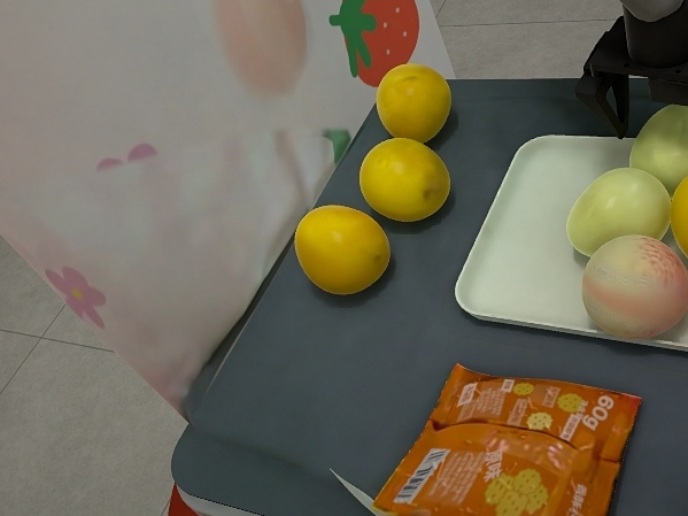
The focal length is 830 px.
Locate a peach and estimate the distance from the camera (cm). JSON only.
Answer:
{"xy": [641, 290], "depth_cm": 58.2}

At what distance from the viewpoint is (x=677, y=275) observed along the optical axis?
0.589 metres

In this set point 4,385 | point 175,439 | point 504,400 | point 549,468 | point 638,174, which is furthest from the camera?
point 4,385

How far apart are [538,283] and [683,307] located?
0.438ft

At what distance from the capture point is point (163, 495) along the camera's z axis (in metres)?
1.635

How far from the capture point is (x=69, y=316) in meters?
2.094

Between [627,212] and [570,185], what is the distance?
129 millimetres

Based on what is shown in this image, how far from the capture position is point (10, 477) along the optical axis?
1812 millimetres

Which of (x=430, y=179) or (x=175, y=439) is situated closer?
(x=430, y=179)

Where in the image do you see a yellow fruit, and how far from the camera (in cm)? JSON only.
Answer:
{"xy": [355, 263], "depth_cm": 72.1}

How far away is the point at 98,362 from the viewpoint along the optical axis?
1.949 meters

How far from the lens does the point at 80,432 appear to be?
182.4 cm

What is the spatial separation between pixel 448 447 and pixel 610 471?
0.374 feet

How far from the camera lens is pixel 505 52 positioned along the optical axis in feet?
7.151

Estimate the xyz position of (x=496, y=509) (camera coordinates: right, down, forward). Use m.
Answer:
(0.102, 0.167, 0.548)

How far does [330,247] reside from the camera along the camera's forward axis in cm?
72.1

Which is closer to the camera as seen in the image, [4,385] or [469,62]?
[4,385]

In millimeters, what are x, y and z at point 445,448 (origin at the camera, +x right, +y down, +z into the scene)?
(73, 138, 598)

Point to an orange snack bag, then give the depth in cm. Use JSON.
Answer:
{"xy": [497, 470], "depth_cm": 56.3}

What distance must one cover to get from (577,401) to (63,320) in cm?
172.4
